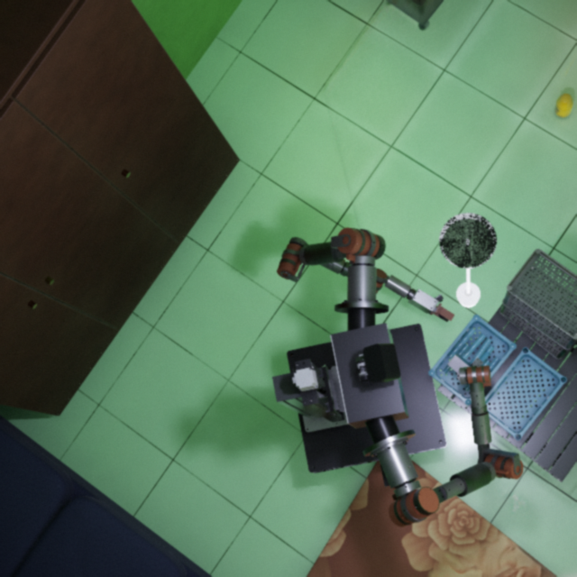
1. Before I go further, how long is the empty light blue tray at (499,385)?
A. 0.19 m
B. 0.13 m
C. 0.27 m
C
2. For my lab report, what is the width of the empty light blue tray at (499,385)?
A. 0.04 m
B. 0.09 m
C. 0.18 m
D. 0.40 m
C
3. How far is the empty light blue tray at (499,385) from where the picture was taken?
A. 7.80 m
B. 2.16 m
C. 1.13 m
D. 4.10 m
D
